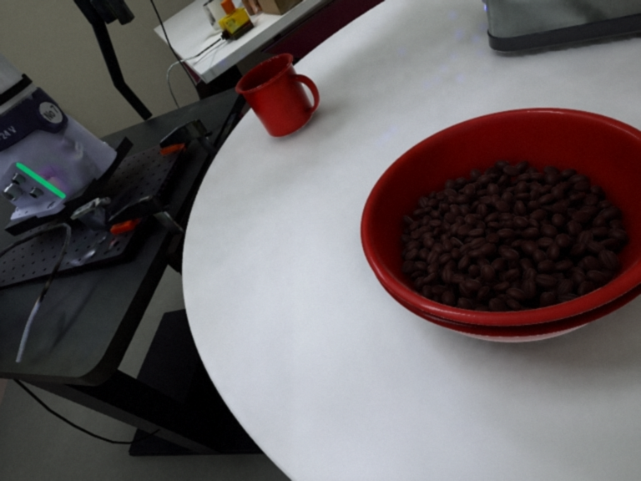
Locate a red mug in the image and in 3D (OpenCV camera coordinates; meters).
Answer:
(280, 118), at (-0.056, -0.172, 0.513)

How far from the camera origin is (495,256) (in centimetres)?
22.9

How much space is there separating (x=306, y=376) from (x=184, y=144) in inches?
22.25

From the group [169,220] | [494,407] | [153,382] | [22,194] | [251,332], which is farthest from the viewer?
[153,382]

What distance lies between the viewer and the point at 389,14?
0.68 m

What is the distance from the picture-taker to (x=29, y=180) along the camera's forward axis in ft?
1.89

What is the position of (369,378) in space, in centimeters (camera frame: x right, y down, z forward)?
(3.3, 9.4, 24.8)

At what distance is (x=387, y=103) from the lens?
1.553ft

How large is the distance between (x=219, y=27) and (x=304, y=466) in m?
1.50

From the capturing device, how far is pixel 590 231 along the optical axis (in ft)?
0.68

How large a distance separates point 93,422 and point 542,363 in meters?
1.67

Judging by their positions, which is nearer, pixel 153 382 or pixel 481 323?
pixel 481 323

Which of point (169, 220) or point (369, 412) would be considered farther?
point (169, 220)

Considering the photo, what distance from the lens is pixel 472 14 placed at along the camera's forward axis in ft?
1.74

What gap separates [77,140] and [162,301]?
1.26 meters

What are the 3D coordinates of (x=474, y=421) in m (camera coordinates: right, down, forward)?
(0.087, 0.102, 0.206)

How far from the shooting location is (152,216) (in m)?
0.59

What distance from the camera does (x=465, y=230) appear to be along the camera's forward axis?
245 millimetres
